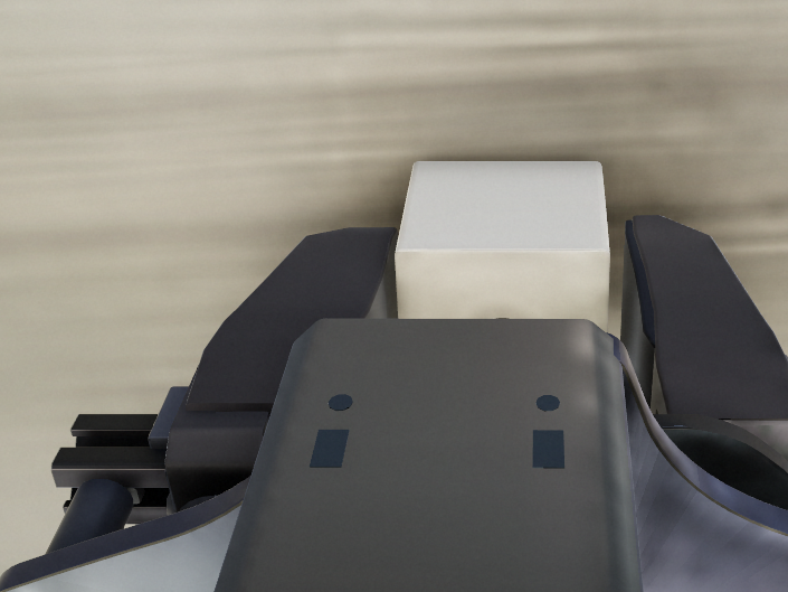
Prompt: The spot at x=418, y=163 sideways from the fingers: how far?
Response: 14 mm left.

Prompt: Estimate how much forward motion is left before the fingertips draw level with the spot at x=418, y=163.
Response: 7 mm.

